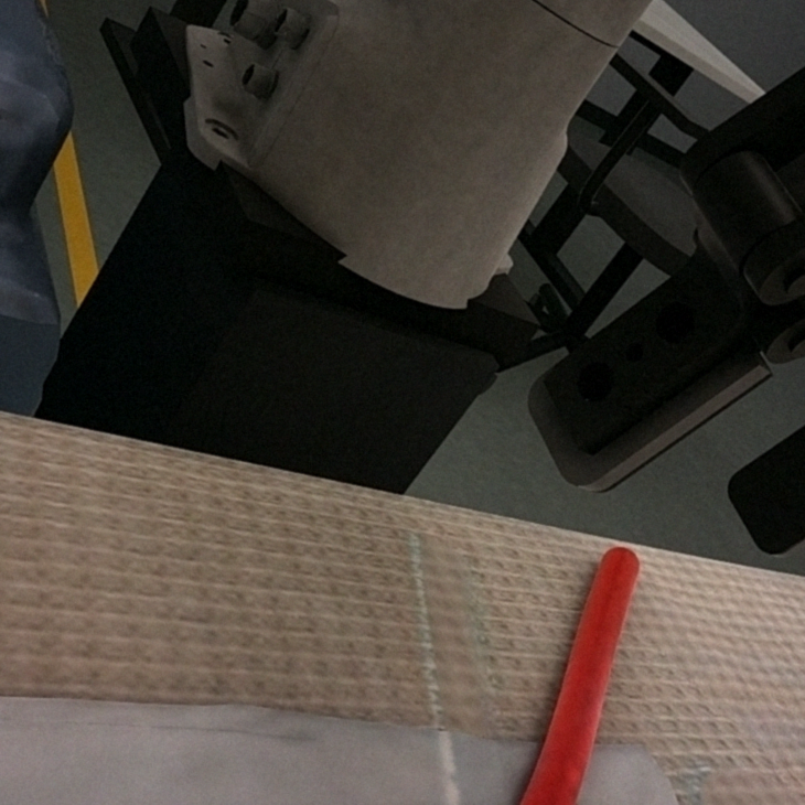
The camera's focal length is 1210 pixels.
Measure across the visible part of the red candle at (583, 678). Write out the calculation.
True size ≈ 1.4 cm
Opposite edges: (565, 673), (606, 686)
Size in pixels = √((606 - 565)² + (686 - 673)²) = 43 px
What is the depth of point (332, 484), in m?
0.427
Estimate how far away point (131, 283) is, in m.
0.603
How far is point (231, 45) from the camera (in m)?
0.633
